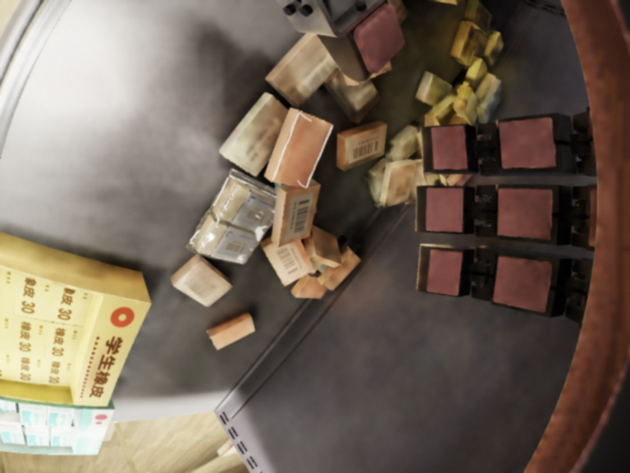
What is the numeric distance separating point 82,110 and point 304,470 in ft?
1.213

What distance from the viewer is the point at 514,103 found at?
0.739ft

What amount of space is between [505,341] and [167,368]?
29.5cm

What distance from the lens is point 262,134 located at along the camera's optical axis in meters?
0.149

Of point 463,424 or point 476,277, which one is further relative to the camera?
point 463,424

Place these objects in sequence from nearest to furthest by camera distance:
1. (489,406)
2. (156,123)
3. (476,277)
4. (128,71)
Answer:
(128,71)
(156,123)
(476,277)
(489,406)

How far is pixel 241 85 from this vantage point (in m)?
0.134

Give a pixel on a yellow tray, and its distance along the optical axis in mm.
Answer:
[40, 262], 99 mm

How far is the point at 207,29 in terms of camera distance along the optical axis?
0.105 metres

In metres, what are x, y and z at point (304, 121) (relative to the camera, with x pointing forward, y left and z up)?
(0.149, 0.005, 0.061)

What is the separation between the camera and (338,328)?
284 mm

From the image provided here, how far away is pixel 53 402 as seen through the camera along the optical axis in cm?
12.8

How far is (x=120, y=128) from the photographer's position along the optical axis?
0.356 feet

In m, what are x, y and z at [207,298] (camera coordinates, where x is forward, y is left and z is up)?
(0.197, 0.077, -0.044)

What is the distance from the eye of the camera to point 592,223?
0.269ft

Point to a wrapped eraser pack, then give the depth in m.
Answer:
[223,230], 0.166 m

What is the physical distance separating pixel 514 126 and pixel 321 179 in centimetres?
13.5

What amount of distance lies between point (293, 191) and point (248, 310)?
13.1 cm

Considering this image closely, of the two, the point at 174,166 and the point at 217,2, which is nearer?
the point at 217,2
